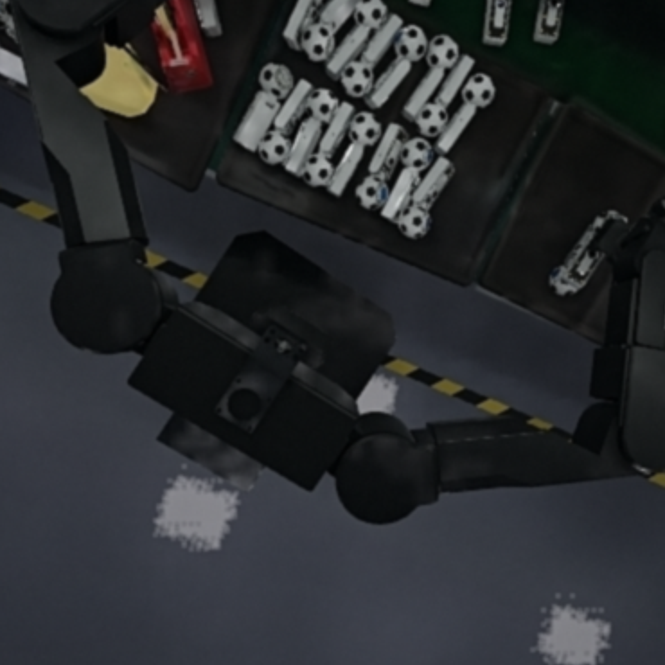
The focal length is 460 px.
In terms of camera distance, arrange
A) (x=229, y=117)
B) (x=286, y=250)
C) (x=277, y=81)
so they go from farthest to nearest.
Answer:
(x=286, y=250)
(x=229, y=117)
(x=277, y=81)

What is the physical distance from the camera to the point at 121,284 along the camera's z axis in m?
0.57

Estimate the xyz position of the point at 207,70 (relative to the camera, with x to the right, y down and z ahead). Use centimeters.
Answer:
(-24.3, -51.7, 90.9)

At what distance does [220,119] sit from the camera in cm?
92.9

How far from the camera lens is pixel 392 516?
60.2 centimetres

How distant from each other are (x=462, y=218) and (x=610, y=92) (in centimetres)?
43.6

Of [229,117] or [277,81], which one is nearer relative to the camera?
[277,81]

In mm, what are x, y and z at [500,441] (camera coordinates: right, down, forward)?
(228, 144, 614)

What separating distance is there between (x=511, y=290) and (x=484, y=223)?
0.16m

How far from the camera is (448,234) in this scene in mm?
969

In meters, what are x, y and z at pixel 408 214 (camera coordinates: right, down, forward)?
(0.155, -0.239, 0.907)

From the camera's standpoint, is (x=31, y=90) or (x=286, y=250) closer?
(x=31, y=90)

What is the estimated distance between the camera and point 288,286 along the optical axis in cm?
147.6

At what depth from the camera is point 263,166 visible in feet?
3.11

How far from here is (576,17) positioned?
92.6cm

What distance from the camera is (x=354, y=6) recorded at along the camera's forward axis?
2.940ft

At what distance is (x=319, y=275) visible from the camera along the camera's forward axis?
57.99 inches

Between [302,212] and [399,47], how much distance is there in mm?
376

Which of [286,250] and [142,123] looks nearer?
[142,123]

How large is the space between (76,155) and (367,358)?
1066 mm

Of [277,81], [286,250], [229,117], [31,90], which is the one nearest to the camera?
[31,90]

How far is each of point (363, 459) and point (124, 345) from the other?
0.32 metres

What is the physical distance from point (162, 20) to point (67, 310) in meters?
0.58
